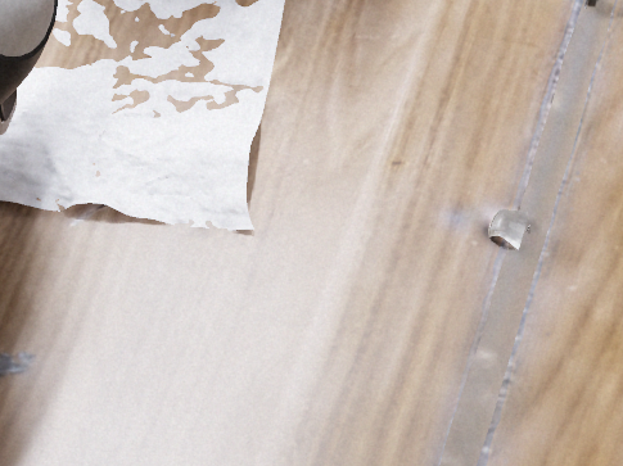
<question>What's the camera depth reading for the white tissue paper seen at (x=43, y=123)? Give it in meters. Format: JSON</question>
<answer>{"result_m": 1.55}</answer>
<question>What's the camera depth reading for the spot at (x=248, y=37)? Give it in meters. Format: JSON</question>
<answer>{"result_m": 1.60}</answer>
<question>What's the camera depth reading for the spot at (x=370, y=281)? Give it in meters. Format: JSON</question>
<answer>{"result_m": 1.50}</answer>
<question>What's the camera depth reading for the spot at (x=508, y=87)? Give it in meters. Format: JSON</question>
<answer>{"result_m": 1.59}</answer>
